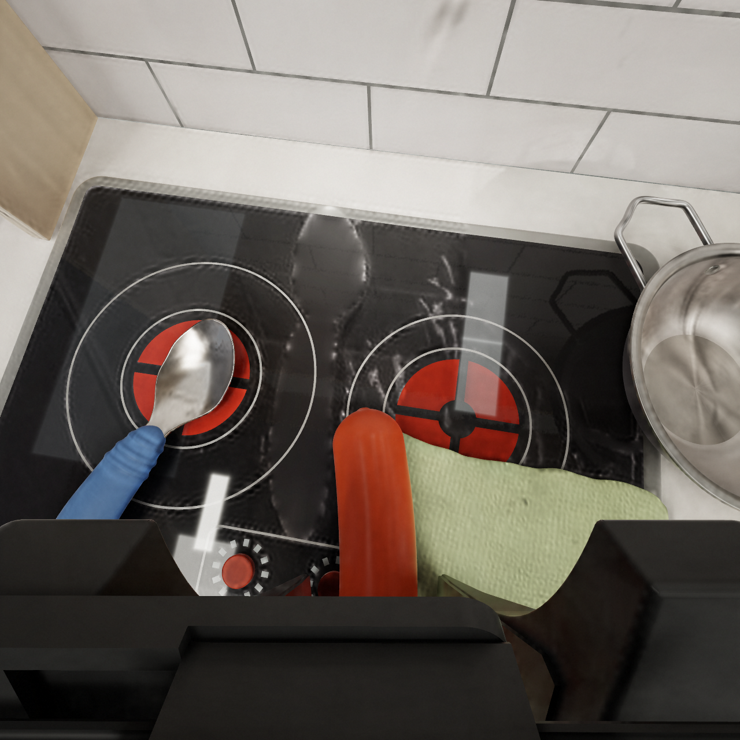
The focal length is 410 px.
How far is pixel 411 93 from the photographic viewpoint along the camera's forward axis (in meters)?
0.175

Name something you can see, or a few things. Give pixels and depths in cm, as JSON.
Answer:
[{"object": "silver metal cookware", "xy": [683, 317], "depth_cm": 17.5}, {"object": "hotdog", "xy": [380, 563], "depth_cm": 13.0}, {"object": "spoon", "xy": [111, 486], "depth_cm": 15.2}]

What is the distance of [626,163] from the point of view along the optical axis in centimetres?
19.1

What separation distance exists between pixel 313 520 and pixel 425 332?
90mm

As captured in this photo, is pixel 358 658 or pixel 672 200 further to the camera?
pixel 672 200

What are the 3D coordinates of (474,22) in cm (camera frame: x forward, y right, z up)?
(14.4, 3.7, 12.1)

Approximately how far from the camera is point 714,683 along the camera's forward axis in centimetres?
4.7

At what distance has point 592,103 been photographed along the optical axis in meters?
0.166

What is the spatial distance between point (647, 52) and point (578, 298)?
8.8cm

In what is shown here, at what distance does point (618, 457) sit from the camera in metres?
0.165

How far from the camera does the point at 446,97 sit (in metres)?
0.174

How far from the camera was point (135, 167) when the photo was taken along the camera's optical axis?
0.688 feet

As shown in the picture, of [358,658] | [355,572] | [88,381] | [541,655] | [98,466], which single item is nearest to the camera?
[358,658]

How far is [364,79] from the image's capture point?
6.78 inches

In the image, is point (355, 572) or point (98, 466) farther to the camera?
point (98, 466)

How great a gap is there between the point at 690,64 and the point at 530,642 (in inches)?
7.55

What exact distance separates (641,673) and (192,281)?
7.68 inches

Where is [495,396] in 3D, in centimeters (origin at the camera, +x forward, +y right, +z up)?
(17.2, 5.2, -1.1)
